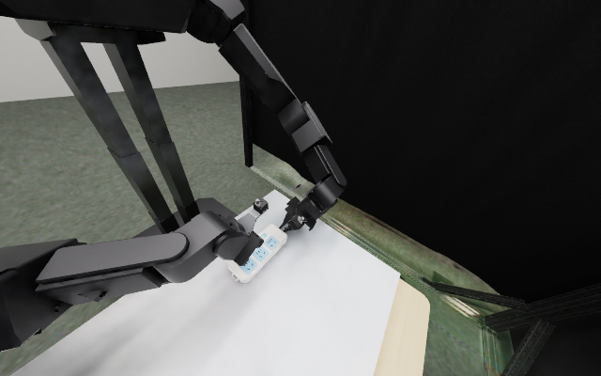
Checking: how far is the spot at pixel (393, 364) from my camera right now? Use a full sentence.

The spot at pixel (393, 364) appears at a camera distance of 38.2 centimetres.

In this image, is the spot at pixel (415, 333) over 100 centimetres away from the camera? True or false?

False

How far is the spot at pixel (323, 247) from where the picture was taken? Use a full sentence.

From where the picture was taken, the spot at pixel (323, 247) is about 54.2 centimetres away.

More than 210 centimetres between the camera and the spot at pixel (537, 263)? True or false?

False

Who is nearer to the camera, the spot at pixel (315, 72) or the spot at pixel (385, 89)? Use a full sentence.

Between the spot at pixel (315, 72) and the spot at pixel (385, 89), the one more in the foreground is the spot at pixel (385, 89).

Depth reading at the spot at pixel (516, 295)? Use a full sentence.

The camera depth at the spot at pixel (516, 295) is 100.9 centimetres.

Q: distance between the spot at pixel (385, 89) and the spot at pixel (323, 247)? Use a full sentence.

distance from the spot at pixel (385, 89) to the spot at pixel (323, 247) is roughly 87.3 centimetres

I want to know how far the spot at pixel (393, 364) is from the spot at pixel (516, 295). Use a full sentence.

The vector from the spot at pixel (393, 364) to the spot at pixel (516, 295) has a length of 123.2 centimetres.

